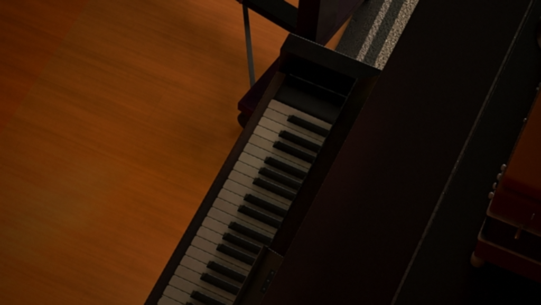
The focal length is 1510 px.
Compute the norm of the vector from the piano lid located at (344,252) to the spot at pixel (240,12).
195 centimetres
What is the direct line distance between the spot at pixel (406,166) and the spot at pixel (361,37)?
178 centimetres
what is distance of the spot at pixel (406,166) to the camera
232 centimetres
Say the depth of the spot at pixel (361,37).
407 centimetres
Please verify whether the lens is less than 100 centimetres from the piano lid located at (344,252). True or false?
false
ok so the spot at pixel (145,73) and the spot at pixel (439,292), which one is further away from the camera in this shot
the spot at pixel (145,73)
is the spot at pixel (240,12) more distant from the lens than the spot at pixel (533,29)
True or false?
true
Estimate how far the spot at pixel (145,73) lies from the spot at pixel (439,292) in the physical scene.
190 centimetres
